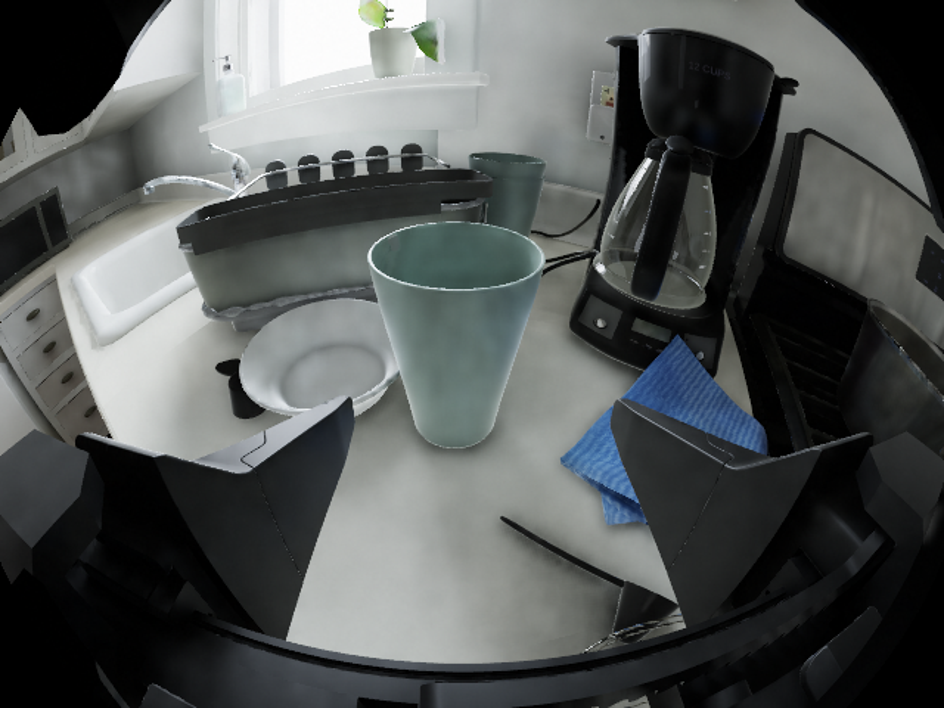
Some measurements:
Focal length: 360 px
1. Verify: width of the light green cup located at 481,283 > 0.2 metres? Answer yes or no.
No
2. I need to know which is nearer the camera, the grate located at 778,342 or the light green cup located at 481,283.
light green cup
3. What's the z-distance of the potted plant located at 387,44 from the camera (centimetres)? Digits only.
45.6
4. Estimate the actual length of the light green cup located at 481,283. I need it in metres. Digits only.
0.115
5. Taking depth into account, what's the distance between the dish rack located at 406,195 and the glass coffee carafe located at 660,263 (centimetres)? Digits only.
20.8
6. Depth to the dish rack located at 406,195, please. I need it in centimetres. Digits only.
27.3
